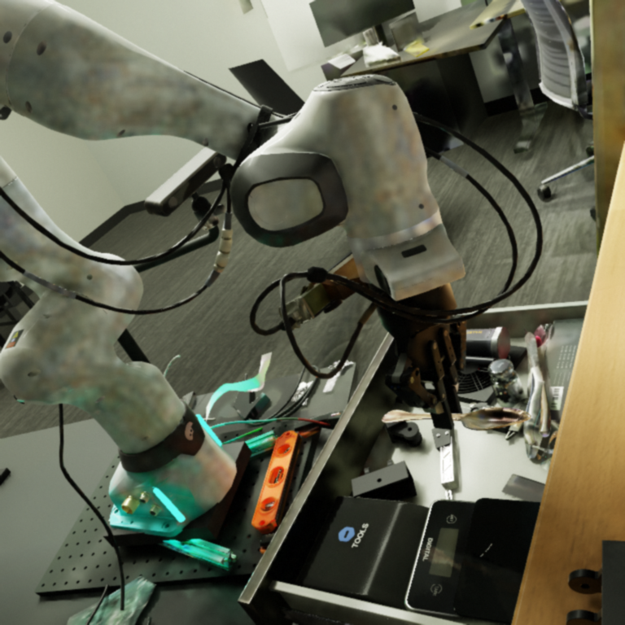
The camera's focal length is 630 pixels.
the plastic bag located at (545, 399) depth from viewpoint: 78.4 centimetres.
the spirit level located at (264, 519) range from camera: 91.1 centimetres.
the spoon located at (494, 414) z-depth: 63.9 centimetres.
the spoon located at (494, 414) / the cylinder located at (507, 382) distance: 22.1 centimetres.
the metal bar located at (447, 456) depth estimate: 82.5 centimetres.
the cylinder located at (507, 382) camera range: 84.5 centimetres.
viewer distance to the spot at pixel (351, 225): 55.9 centimetres.
